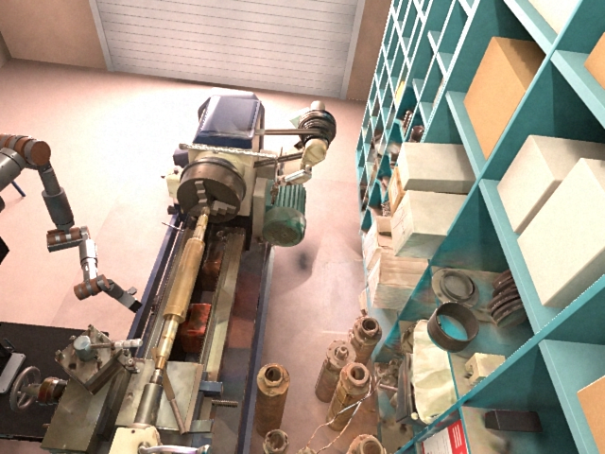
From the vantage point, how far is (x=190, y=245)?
1.398 metres

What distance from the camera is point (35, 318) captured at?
92.32 inches

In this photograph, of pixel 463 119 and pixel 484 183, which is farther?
pixel 463 119

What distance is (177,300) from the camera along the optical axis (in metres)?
1.253

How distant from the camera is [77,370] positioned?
42.30 inches

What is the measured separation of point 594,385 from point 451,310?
56.1cm

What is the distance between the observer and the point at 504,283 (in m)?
1.226

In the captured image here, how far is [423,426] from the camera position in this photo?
1393mm

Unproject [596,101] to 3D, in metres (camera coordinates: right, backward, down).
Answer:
(0.506, -0.696, -0.215)

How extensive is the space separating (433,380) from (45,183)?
1.467 metres

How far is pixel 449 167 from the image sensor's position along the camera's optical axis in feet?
4.659

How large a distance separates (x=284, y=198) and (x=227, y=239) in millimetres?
424

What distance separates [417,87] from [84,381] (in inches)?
63.55

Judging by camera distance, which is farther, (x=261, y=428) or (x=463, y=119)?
(x=261, y=428)

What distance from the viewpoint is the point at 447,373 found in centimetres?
131.7

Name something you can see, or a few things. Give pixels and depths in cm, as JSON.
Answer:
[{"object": "lathe chuck", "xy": [222, 176], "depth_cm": 153.0}, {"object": "white carton", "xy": [421, 234], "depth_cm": 126.4}, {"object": "flat hand file", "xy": [169, 390], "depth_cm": 124.4}, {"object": "round metal flange", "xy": [459, 291], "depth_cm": 130.7}]

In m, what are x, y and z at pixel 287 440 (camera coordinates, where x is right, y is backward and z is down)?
(-0.056, -1.548, 0.815)

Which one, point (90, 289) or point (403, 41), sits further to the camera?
point (403, 41)
